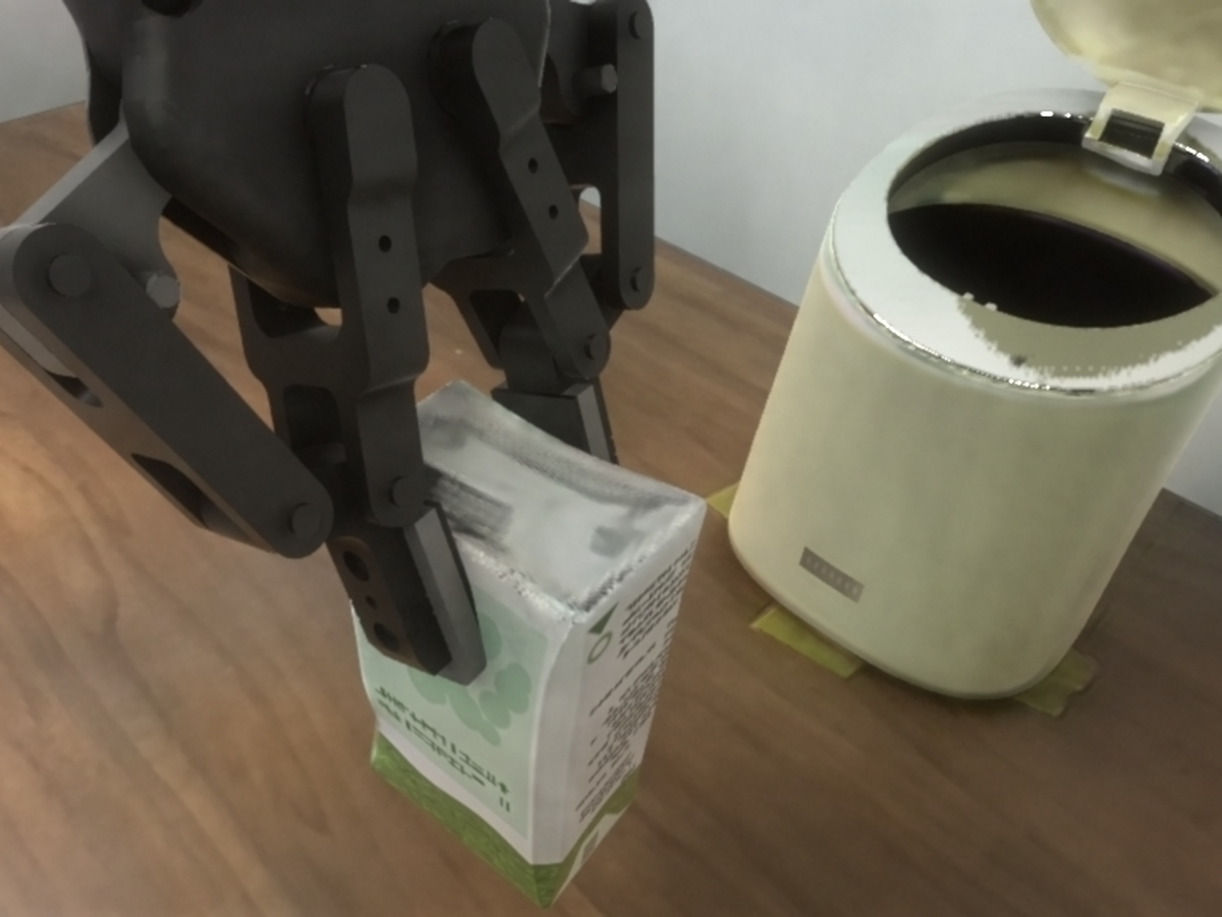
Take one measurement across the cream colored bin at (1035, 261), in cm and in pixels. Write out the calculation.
Physical size: about 12.0 cm
Opposite edges: (816, 259), (1172, 468)
Size in pixels = sqrt((1172 - 816)^2 + (468 - 259)^2) = 413 px
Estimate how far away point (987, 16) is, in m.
0.49
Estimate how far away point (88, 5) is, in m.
0.12
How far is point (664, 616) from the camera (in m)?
0.19
